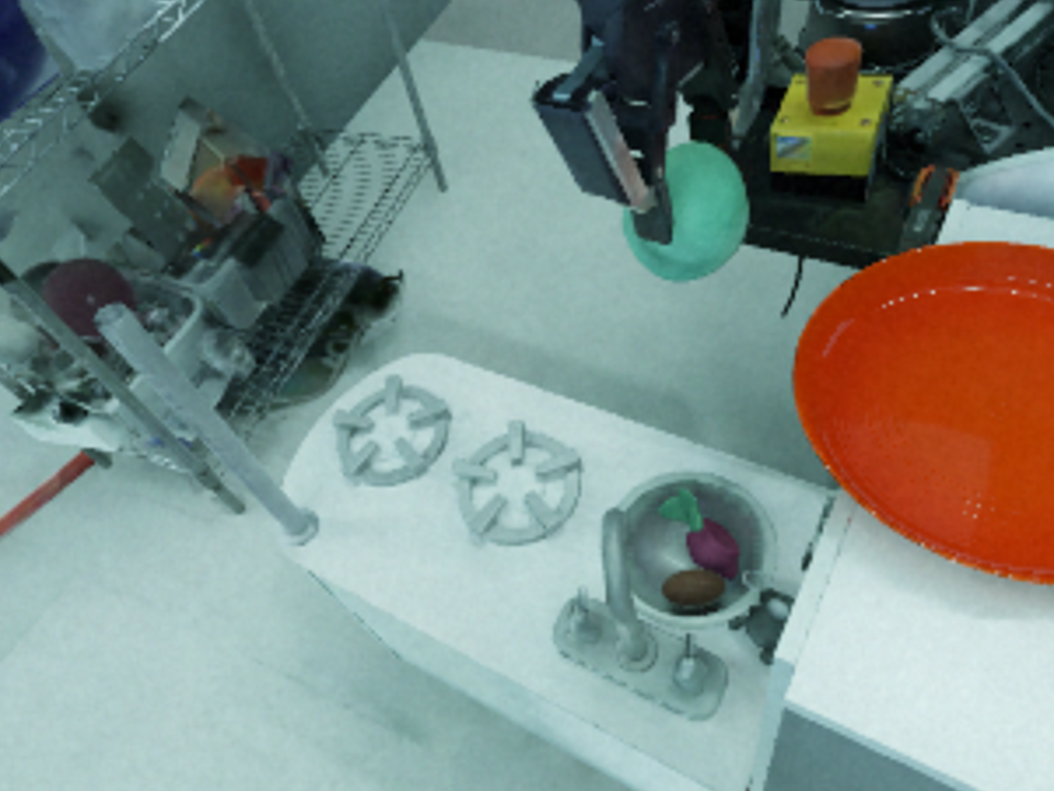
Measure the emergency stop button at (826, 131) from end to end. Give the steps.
Physical size ≈ 11.0 cm
Edge pixels: (818, 195), (838, 38)
Size in the image = √((838 − 818)² + (195 − 38)²) = 158 px
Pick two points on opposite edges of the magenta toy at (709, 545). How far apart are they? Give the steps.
Physical size ≈ 9.8 cm
Edge pixels: (665, 501), (738, 573)
Size in the image = √((738 − 665)² + (573 − 501)²) = 103 px
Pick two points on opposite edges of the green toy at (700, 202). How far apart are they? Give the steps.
Physical size ≈ 6.4 cm
Edge pixels: (651, 269), (731, 162)
Size in the image = √((731 − 651)² + (269 − 162)²) = 134 px
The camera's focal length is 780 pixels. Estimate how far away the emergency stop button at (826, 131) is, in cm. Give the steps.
Depth = focal length × physical size ÷ size in the image = 780 × 11.0 ÷ 158 = 54.3 cm
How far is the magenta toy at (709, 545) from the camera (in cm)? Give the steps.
Depth = focal length × physical size ÷ size in the image = 780 × 9.8 ÷ 103 = 74.2 cm
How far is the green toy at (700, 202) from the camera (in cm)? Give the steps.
Depth = focal length × physical size ÷ size in the image = 780 × 6.4 ÷ 134 = 37.3 cm
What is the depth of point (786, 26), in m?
1.953
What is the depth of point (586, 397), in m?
1.424
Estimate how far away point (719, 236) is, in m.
0.381
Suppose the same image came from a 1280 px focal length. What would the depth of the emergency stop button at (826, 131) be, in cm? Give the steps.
Depth = focal length × physical size ÷ size in the image = 1280 × 11.0 ÷ 158 = 89.1 cm
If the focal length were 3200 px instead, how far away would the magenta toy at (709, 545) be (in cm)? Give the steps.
Depth = focal length × physical size ÷ size in the image = 3200 × 9.8 ÷ 103 = 304.5 cm
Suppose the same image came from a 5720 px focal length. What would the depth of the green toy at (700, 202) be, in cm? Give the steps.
Depth = focal length × physical size ÷ size in the image = 5720 × 6.4 ÷ 134 = 273.2 cm
